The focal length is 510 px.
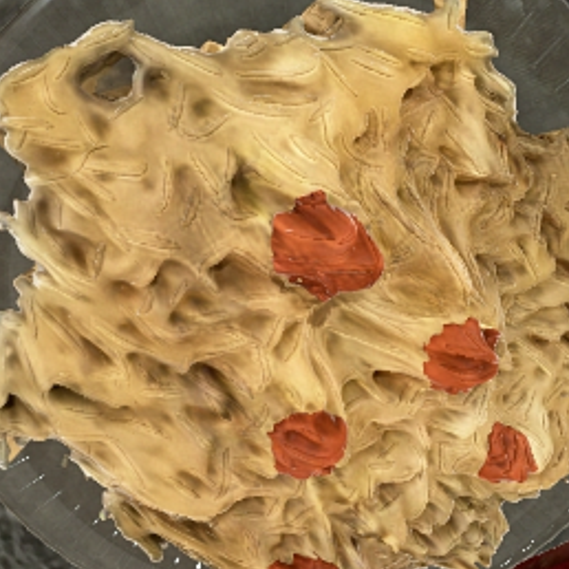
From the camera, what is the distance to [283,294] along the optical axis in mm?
100

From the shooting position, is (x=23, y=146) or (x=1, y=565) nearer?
(x=23, y=146)

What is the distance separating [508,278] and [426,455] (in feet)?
0.174

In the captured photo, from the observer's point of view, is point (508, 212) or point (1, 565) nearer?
point (508, 212)

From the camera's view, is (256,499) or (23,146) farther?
(256,499)

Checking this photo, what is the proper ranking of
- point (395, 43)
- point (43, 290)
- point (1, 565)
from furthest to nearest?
point (1, 565), point (43, 290), point (395, 43)

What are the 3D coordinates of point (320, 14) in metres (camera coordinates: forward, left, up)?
(0.100, -0.008, 0.059)

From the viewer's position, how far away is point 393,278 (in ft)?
0.347

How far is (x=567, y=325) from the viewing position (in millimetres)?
124

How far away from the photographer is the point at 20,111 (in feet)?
0.321

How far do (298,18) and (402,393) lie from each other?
90mm

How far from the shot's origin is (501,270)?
0.121 meters

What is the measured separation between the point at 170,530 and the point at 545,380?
0.116 meters

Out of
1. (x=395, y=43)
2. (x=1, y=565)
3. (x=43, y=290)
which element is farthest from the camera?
(x=1, y=565)

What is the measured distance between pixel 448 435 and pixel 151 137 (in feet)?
0.344

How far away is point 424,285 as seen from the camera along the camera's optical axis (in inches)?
4.02

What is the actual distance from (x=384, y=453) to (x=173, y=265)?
0.074m

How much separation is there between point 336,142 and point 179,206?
33 millimetres

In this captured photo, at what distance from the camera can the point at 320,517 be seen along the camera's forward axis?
0.120 meters

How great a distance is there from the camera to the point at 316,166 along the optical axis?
9.5 cm

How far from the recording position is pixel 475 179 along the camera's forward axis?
11.1 cm

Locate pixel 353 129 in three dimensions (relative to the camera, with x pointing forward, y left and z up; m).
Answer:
(0.097, -0.014, 0.031)

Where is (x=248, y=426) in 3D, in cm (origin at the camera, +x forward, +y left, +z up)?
(11.0, 0.8, -3.2)
